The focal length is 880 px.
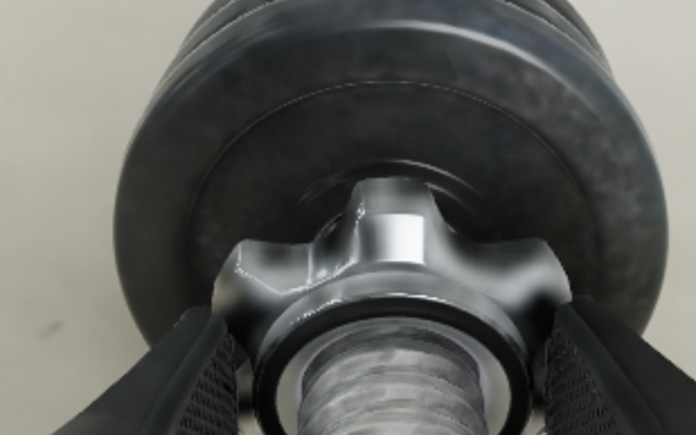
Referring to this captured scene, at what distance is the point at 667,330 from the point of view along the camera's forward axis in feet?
0.747

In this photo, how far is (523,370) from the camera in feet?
0.374

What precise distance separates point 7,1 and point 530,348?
24.6cm

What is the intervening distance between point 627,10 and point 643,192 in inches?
11.86

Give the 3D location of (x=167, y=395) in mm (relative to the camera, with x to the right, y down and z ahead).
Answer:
(-20, 19, 97)

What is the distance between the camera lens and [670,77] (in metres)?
0.356

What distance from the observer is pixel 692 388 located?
94 millimetres

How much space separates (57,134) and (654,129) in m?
0.204

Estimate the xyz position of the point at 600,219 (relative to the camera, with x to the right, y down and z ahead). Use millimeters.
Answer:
(40, 0, 138)

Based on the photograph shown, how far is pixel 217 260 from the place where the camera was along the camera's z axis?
0.148m

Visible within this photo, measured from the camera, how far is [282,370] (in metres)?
0.115

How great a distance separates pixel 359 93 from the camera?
0.433ft

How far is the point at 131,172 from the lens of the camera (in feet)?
0.456

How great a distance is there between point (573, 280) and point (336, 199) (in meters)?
0.042
